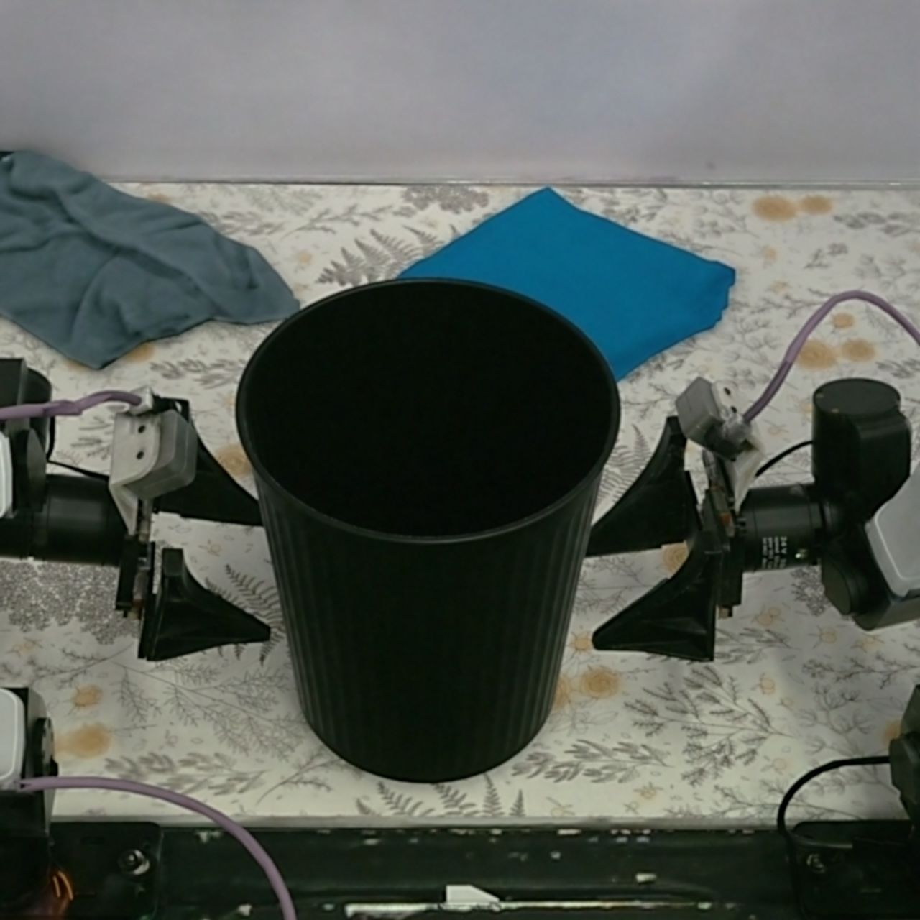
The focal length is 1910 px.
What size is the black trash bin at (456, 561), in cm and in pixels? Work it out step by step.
Physical size ≈ 33.5 cm
Opposite edges: (397, 278), (507, 761)
Size in the image = √((507 − 397)² + (761 − 278)²) = 495 px
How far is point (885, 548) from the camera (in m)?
1.166
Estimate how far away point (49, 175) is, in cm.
175.0
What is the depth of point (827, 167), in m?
1.819
